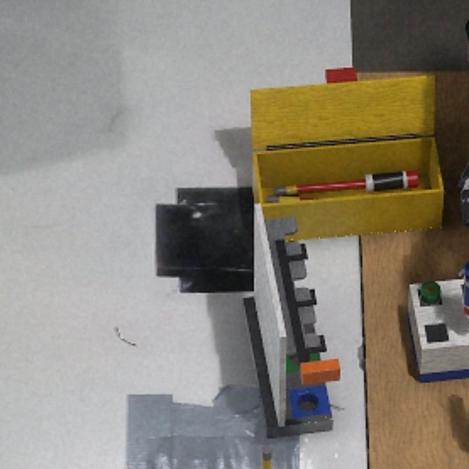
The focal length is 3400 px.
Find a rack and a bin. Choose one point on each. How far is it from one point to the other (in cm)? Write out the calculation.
Rack: pixel (285, 307), depth ≈ 368.8 cm
Bin: pixel (339, 148), depth ≈ 393.7 cm
Gap across the image ≈ 19.3 cm
Depth gap = 393.7 - 368.8 = 24.9 cm
Total distance = sqrt(gap across the image^2 + depth gap^2) = sqrt(19.3^2 + 24.9^2) = 31.5 cm
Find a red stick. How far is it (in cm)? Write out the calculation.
Pixel: (380, 185)
Edge pixels: (274, 192), (418, 178)
Size in the image = sqrt((418 - 274)^2 + (192 - 178)^2) = 145 px
Real size ≈ 16.9 cm
Distance = focal length * real size / size in the image = 3400 * 16.9 / 145 = 396.3 cm
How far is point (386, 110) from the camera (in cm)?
391.9
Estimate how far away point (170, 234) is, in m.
3.946
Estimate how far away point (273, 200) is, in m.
3.954
